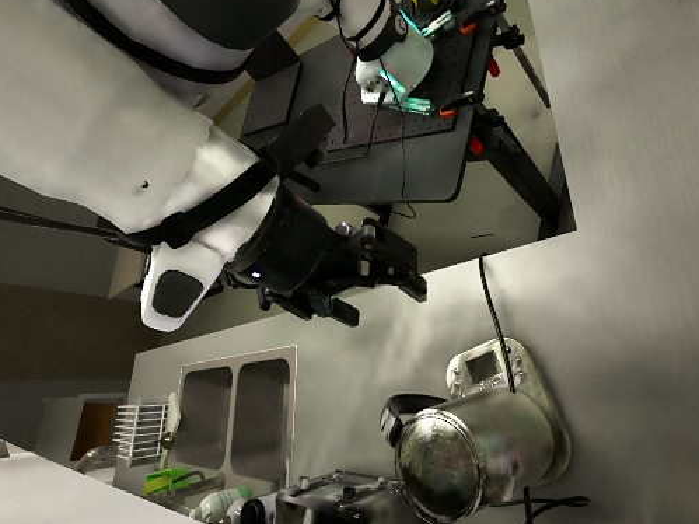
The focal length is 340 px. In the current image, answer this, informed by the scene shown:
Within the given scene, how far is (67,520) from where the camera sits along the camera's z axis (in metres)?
0.246

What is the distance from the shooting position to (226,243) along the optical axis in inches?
8.79

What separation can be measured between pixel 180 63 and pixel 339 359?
0.745 meters

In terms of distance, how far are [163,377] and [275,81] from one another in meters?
1.381

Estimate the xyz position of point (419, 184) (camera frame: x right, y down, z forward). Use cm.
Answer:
(17.7, -17.9, 79.1)

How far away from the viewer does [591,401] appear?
446mm

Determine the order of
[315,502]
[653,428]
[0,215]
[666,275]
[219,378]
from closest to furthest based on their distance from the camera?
[0,215] → [653,428] → [666,275] → [315,502] → [219,378]

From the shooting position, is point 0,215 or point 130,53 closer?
point 0,215

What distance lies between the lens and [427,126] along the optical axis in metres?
0.798

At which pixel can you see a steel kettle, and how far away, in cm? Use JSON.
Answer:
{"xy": [482, 470], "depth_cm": 31.8}

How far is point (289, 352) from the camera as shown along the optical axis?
102.9cm

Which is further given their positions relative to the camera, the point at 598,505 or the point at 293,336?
the point at 293,336

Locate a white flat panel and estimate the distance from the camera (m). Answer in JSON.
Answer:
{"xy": [2, 488], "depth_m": 0.366}

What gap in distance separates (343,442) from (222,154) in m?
0.754

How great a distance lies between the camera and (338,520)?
1.706ft

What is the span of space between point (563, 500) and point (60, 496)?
535mm

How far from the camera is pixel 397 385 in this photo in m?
0.716

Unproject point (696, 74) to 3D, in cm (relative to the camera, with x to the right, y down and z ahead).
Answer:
(53.2, -28.4, 45.5)

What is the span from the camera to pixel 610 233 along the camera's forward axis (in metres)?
0.487
